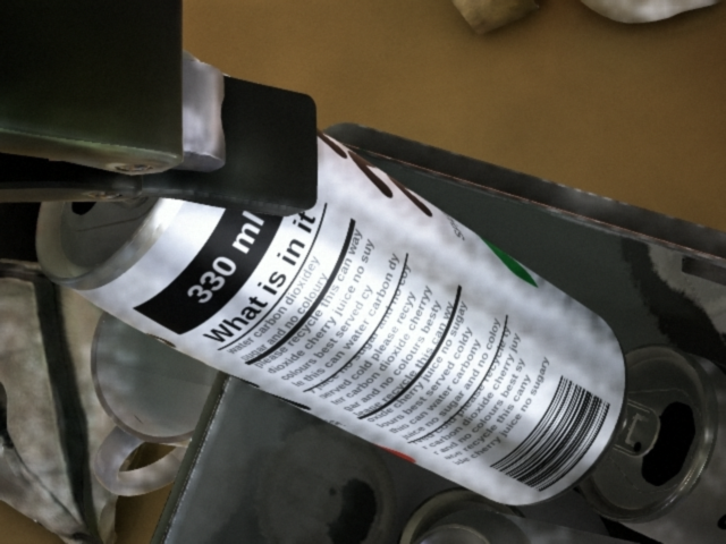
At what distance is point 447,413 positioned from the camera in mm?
287

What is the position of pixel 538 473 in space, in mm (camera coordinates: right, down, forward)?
(43, 50, 311)

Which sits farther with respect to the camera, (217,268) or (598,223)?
(598,223)

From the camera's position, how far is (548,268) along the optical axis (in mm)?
374

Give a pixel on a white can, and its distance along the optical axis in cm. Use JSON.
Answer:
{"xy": [492, 406], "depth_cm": 29.1}

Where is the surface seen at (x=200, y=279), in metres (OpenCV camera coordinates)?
(-0.032, 0.001, 0.244)

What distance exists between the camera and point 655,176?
2.131 feet

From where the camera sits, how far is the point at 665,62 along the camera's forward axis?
66.0 cm

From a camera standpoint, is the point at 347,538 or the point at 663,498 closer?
the point at 663,498

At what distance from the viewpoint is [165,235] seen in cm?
23.7

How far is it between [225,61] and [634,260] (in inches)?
19.63

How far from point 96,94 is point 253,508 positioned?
0.198 metres

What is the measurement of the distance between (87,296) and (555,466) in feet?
0.413

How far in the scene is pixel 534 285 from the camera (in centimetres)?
30.6

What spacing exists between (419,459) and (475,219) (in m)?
0.072

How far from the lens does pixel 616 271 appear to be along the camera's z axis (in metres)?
0.334

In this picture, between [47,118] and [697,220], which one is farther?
[697,220]

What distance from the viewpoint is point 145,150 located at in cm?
17.3
